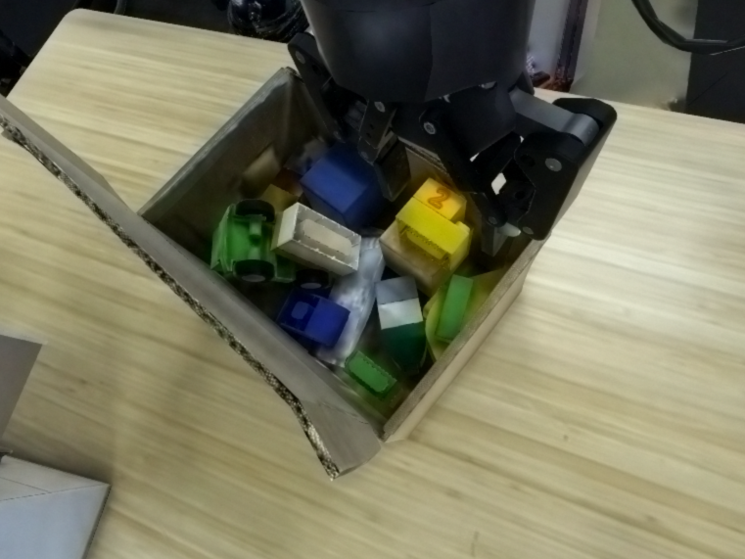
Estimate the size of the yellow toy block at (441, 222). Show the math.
Real size ≈ 4.9 cm
Edges: (408, 200), (467, 241)
Size in the image = √((467 − 408)² + (241 − 200)²) = 72 px
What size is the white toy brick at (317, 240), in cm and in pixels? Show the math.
Real size ≈ 7.0 cm
Edges: (276, 223), (358, 258)
Size in the image = √((358 − 276)² + (258 − 223)²) = 89 px
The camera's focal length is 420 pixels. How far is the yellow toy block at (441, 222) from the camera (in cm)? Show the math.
Depth = focal length × real size ÷ size in the image = 420 × 4.9 ÷ 72 = 28.6 cm
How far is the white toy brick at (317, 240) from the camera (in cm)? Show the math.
Depth = focal length × real size ÷ size in the image = 420 × 7.0 ÷ 89 = 33.0 cm
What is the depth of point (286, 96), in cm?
33.6
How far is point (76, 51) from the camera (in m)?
0.52
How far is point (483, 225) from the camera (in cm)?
21.6
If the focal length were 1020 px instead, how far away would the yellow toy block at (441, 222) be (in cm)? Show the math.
Depth = focal length × real size ÷ size in the image = 1020 × 4.9 ÷ 72 = 69.4 cm
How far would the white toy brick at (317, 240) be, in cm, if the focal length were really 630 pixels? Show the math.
Depth = focal length × real size ÷ size in the image = 630 × 7.0 ÷ 89 = 49.6 cm
